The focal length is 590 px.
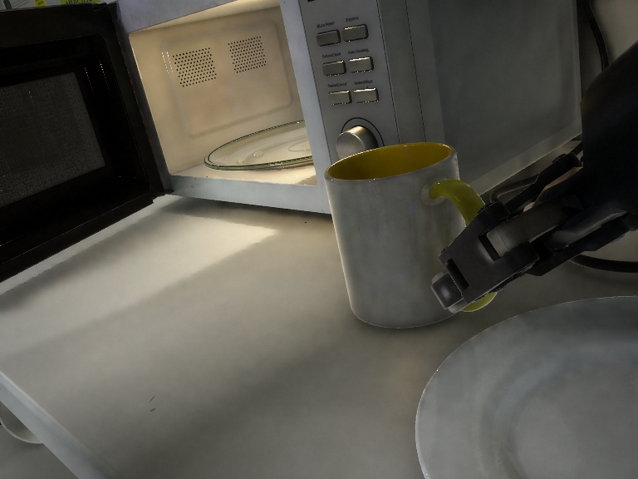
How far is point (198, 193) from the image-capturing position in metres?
0.71

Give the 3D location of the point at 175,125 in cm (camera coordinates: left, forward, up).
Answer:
(18.1, 74.7, 14.3)

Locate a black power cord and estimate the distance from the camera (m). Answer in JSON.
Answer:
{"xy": [598, 263], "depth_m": 0.361}

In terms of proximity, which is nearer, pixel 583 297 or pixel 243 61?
pixel 583 297

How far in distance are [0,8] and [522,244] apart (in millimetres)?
1863

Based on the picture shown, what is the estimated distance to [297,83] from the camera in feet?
1.70

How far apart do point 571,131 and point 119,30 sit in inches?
20.61

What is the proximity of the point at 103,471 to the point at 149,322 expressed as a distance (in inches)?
6.43

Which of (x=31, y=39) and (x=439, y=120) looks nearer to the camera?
(x=439, y=120)

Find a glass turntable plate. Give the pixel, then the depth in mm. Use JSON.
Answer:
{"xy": [277, 139], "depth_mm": 783}

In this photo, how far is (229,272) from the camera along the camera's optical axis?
511 millimetres

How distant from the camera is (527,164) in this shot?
55.2cm

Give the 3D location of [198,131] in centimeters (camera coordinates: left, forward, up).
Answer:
(15.7, 76.7, 13.9)

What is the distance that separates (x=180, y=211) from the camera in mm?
741

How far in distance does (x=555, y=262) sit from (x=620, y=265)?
13.1 centimetres

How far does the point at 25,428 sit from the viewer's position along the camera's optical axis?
0.69 metres

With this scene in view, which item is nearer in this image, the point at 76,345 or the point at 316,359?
the point at 316,359

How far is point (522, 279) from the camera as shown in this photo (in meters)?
0.39

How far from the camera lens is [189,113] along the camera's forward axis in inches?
29.74
